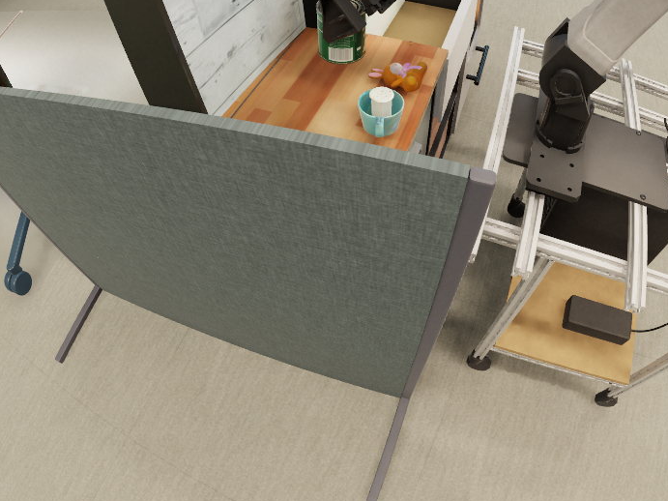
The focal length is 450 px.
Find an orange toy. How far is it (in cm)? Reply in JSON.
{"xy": [413, 81], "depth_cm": 57.5}
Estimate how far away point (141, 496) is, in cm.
75.8
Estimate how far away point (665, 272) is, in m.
0.94
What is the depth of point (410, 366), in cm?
65.3
